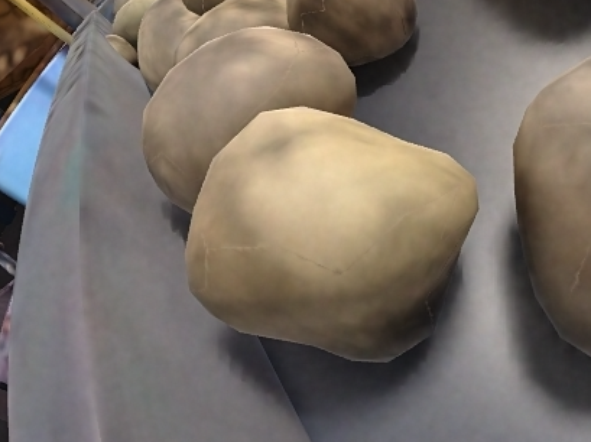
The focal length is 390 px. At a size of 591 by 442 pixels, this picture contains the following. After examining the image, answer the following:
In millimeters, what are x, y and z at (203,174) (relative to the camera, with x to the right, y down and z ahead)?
(-17, -8, 69)

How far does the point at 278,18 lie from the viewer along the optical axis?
10.4cm

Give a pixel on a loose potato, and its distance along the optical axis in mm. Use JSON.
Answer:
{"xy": [369, 270], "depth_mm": 40}

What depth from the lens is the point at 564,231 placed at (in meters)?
0.040

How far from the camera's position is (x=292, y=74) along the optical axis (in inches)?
2.65

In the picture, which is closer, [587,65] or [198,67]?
[587,65]

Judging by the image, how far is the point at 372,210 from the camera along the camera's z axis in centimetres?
3.9

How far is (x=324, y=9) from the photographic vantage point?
9.0cm

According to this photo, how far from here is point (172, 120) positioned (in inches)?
2.69

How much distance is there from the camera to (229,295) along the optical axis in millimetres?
45

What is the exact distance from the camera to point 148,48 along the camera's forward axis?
0.128 m

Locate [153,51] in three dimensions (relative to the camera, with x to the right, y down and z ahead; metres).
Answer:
(-0.051, -0.062, 0.126)

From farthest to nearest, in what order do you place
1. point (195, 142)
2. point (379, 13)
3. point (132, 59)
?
point (132, 59) > point (379, 13) > point (195, 142)

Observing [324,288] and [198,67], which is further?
[198,67]

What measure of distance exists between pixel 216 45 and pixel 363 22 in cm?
4.1

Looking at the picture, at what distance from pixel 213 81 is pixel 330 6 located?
0.044m

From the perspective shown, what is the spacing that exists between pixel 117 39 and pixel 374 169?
0.232m

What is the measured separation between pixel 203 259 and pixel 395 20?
7.9 centimetres
